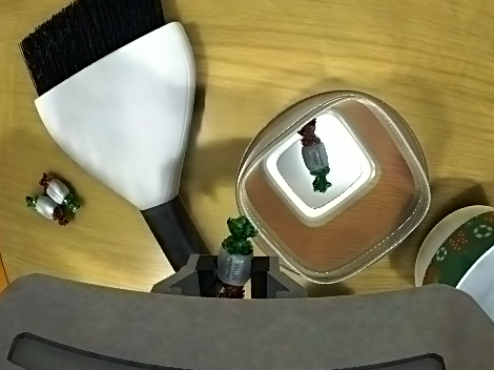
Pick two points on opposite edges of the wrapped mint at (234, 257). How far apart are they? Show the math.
True span ≈ 1.8 cm
Edges: (217, 254), (251, 260)
Apparent span = √((251 − 217)² + (260 − 254)²) = 35 px
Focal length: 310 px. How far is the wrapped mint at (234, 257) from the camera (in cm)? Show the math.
Depth = focal length × true span ÷ apparent span = 310 × 1.8 ÷ 35 = 15.9 cm
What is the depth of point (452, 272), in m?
0.193
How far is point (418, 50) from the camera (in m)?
0.237
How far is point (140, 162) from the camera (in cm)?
23.1
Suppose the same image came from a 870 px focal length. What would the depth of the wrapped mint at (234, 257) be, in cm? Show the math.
Depth = focal length × true span ÷ apparent span = 870 × 1.8 ÷ 35 = 44.7 cm
